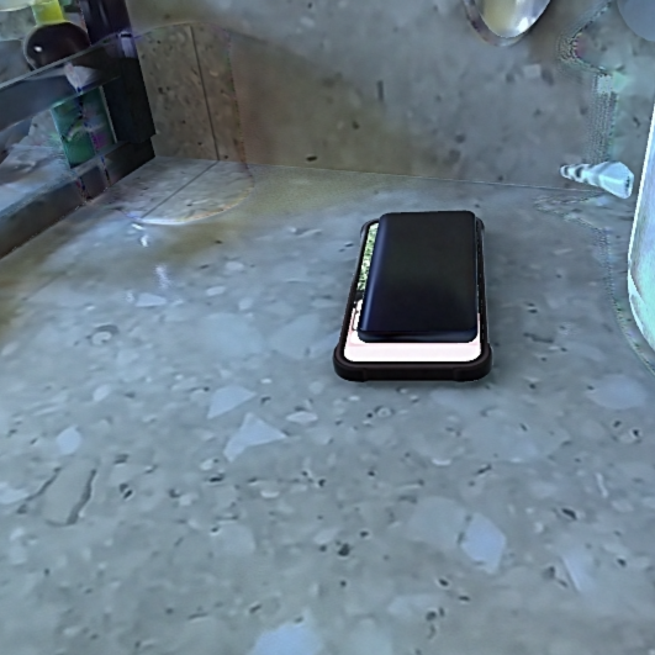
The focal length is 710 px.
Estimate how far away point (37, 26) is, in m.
0.58
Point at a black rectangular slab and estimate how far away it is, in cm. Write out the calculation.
Pixel: (420, 275)
Edge pixels: (367, 276), (477, 276)
Size in the image = 477 − 367 = 110 px
Actual size ≈ 6.4 cm
Depth = focal length × actual size ÷ size in the image = 710 × 6.4 ÷ 110 = 41.3 cm
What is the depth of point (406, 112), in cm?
54.8
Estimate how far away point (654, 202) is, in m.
0.32
